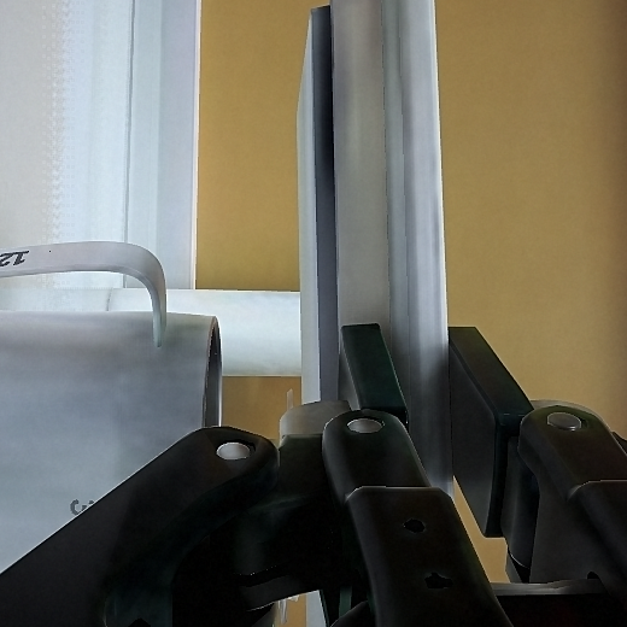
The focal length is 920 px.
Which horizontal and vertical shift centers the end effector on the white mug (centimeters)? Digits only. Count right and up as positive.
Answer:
-9.1, -5.4
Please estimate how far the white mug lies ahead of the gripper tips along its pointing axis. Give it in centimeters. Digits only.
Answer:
7.7
